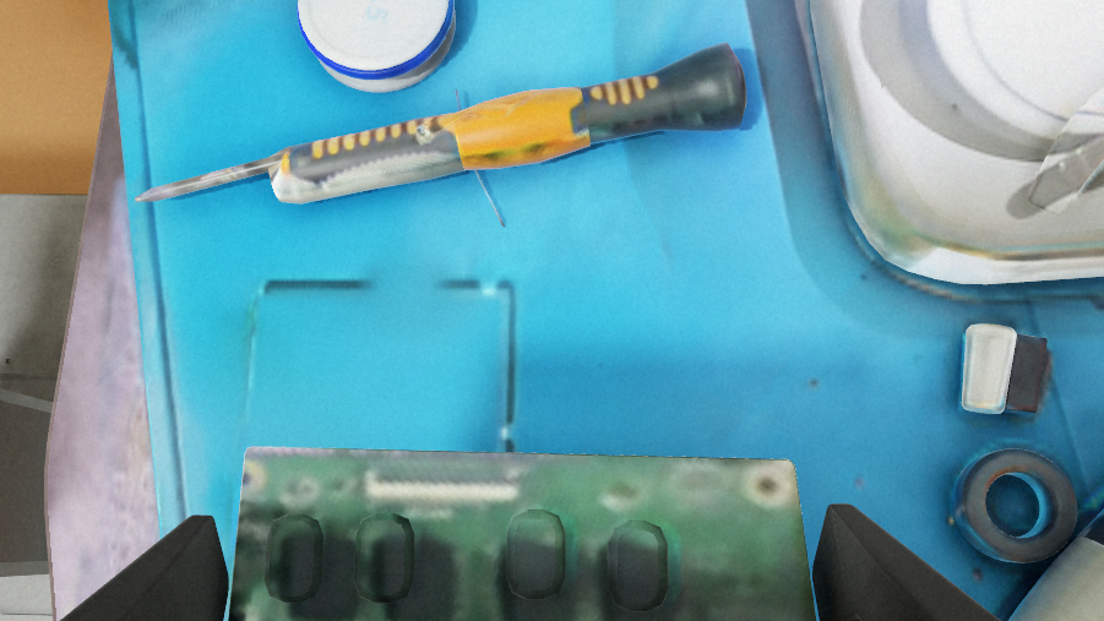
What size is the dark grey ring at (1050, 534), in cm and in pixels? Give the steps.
Physical size ~ 2.2 cm
Opposite edges: (1014, 448), (1014, 561)
Size in pixels = 561 - 448 = 113 px
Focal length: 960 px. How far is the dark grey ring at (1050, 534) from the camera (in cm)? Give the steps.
Depth = focal length * physical size / size in pixels = 960 * 2.2 / 113 = 18.7 cm
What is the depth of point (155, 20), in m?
0.227
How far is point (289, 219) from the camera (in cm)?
21.5
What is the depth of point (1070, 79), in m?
0.185
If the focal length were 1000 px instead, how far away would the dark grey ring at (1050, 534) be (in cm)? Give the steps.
Depth = focal length * physical size / size in pixels = 1000 * 2.2 / 113 = 19.5 cm
